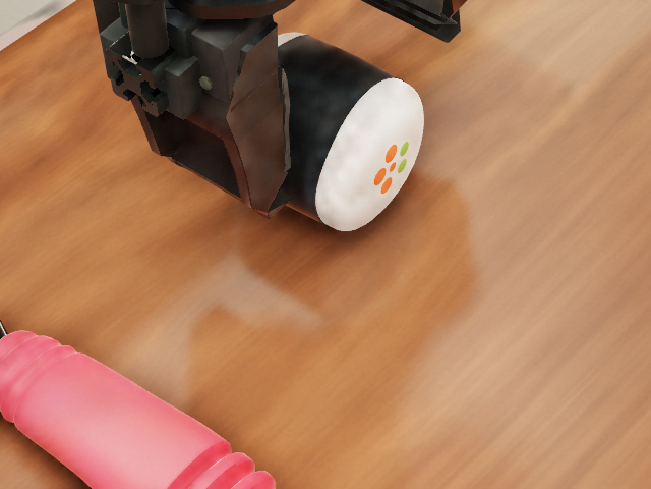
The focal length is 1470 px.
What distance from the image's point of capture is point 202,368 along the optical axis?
28.9 centimetres

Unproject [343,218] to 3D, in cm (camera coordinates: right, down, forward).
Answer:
(0.4, -0.5, 29.8)

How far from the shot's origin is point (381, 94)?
29.1 cm

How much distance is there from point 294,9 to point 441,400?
120mm

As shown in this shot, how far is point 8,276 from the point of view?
12.07 inches

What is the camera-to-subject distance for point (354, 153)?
0.947 feet

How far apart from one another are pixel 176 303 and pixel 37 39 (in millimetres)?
91

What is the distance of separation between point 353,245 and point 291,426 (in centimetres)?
4.7

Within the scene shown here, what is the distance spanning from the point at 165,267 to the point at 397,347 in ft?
0.172

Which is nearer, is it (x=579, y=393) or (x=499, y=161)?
(x=579, y=393)

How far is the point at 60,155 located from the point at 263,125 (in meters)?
0.084

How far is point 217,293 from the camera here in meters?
0.301

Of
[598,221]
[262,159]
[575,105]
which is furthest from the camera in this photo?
[575,105]

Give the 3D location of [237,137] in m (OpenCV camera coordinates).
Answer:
(-0.015, -0.019, 0.255)

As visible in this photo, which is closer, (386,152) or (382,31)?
(386,152)

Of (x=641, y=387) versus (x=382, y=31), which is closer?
(x=641, y=387)

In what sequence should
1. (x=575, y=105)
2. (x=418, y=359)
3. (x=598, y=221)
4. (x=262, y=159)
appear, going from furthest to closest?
(x=575, y=105) → (x=598, y=221) → (x=418, y=359) → (x=262, y=159)

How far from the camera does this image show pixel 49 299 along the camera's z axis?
11.90 inches

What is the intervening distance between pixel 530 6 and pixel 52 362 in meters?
0.152

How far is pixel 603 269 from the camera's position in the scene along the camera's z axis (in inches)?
11.89

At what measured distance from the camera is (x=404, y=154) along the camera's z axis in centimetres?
30.3

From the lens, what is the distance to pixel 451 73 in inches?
13.46

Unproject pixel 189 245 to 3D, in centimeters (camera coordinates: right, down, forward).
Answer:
(-2.9, 0.0, 31.0)
